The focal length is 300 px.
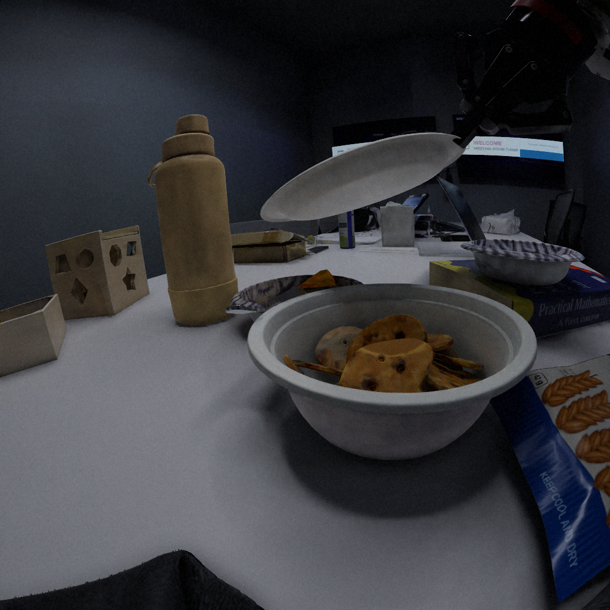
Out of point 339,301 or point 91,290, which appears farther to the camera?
point 91,290

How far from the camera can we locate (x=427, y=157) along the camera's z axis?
206 mm

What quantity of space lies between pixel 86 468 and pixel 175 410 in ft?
0.248

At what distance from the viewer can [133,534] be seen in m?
0.088

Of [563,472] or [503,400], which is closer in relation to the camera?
[563,472]

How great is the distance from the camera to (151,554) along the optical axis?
8.0 cm

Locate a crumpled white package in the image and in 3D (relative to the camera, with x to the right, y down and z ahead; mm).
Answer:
(488, 224), at (1034, -452, 1415)

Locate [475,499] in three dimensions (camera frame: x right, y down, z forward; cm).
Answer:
(7.6, 8.7, 9.7)

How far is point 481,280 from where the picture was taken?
274 mm

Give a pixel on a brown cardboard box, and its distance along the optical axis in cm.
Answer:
(246,252), 79.9 cm

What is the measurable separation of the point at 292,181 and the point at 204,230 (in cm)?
15.5

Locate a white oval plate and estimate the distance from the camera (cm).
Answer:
[370,178], 21.9 cm

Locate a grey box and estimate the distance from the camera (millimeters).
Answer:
(391, 232), 920 millimeters

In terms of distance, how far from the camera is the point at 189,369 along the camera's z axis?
0.242 m

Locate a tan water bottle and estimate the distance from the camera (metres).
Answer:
[201, 218], 0.312 metres

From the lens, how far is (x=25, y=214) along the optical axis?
100.2 cm

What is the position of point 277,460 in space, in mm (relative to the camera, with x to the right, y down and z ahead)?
(-14, 81, 140)

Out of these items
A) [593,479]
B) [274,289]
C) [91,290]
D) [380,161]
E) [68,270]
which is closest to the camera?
[593,479]

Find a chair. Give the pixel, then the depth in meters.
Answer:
(566, 222), 1.339 meters

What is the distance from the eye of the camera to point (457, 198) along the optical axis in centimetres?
70.7

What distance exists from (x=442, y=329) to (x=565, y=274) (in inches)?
7.16

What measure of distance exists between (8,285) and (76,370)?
1.467 m

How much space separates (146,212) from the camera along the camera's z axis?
1.705m
